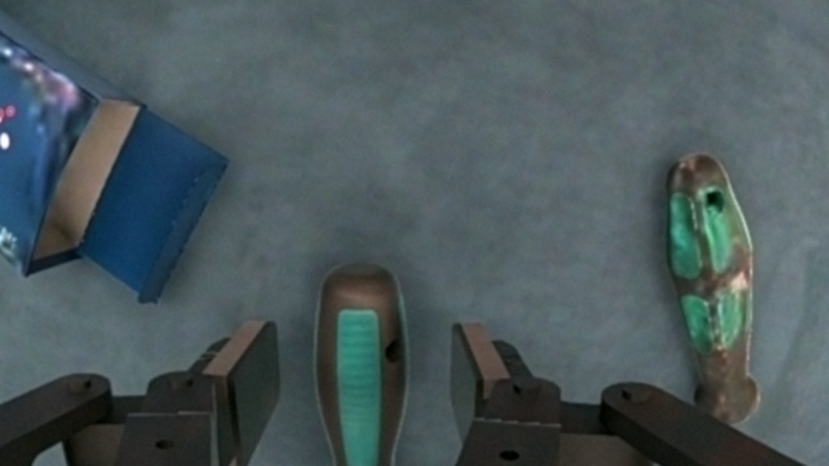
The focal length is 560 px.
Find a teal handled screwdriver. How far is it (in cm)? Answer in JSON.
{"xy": [364, 320], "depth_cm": 13.0}
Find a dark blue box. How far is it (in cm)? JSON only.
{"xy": [147, 195], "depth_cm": 14.9}
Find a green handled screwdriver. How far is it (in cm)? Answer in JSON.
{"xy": [698, 189], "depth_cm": 13.4}
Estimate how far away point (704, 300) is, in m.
0.136
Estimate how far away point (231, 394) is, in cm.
9.7
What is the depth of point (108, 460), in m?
0.079
